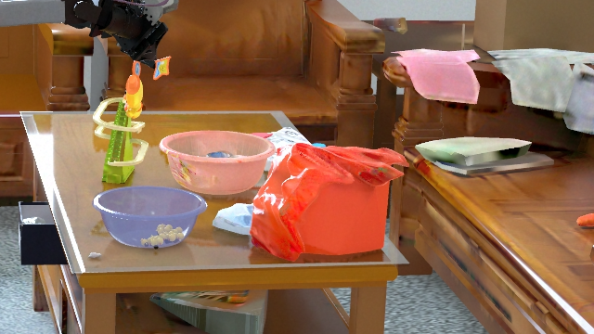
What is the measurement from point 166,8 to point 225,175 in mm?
429

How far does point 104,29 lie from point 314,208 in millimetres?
571

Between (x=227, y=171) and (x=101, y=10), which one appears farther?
(x=227, y=171)

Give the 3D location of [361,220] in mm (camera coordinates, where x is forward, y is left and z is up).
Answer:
(4035, -130, -107)

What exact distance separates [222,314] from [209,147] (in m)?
0.54

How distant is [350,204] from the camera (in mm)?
4019

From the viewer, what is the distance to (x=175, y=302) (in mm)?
4302

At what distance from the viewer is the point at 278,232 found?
4007mm

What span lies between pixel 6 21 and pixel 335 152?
28.02 inches

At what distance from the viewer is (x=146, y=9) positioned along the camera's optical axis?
13.672 ft

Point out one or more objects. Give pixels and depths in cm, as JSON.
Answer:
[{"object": "red plastic bag", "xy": [347, 196], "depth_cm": 401.6}, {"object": "orange toy flag", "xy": [163, 62], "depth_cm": 435.0}, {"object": "pink plastic basin", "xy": [182, 149], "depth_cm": 453.6}, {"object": "toy slide track", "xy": [115, 173], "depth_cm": 447.6}, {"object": "purple bowl", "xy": [163, 210], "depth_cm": 416.6}]

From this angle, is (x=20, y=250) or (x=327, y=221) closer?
(x=327, y=221)

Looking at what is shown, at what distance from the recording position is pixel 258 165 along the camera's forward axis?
14.472ft

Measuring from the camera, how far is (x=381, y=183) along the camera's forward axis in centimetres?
401.5

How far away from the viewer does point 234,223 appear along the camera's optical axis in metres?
4.14

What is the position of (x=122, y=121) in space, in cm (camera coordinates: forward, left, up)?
(453.6, 39.4, 10.4)

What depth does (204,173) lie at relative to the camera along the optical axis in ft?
14.34

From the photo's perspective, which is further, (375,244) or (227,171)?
(227,171)
